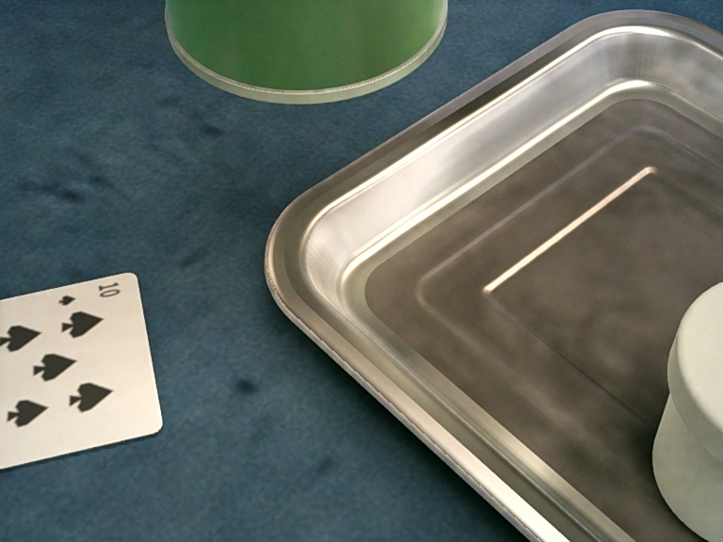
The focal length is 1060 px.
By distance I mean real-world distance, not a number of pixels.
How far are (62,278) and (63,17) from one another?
0.432 ft

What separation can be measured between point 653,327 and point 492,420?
57mm

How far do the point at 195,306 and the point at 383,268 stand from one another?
56 mm

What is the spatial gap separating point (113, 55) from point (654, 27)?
0.192 metres

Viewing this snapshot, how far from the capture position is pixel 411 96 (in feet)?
1.205

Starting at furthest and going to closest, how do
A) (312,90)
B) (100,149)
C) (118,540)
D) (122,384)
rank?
(100,149)
(122,384)
(118,540)
(312,90)

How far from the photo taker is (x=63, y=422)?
27.9cm

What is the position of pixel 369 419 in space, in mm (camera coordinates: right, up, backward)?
(2, -40, -282)

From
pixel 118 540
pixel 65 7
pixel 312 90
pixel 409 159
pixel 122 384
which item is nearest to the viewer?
pixel 312 90

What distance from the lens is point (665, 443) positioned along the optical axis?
25.3 centimetres

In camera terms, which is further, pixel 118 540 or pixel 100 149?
pixel 100 149

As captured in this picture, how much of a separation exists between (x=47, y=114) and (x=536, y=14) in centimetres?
18.2

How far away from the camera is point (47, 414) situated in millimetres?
281

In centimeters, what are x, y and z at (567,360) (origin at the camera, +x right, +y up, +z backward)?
(5.7, -2.5, -29.1)

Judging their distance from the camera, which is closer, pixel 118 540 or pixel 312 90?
pixel 312 90

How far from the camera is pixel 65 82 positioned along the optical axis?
374 mm

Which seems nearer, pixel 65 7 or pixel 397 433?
pixel 397 433

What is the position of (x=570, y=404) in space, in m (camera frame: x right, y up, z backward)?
(0.056, -0.035, -0.281)

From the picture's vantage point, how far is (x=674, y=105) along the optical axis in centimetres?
36.0

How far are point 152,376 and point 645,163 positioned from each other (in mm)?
170

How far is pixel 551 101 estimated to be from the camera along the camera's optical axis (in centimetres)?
35.1

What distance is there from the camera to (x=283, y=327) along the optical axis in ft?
0.991

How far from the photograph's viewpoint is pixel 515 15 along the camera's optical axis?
1.302 ft
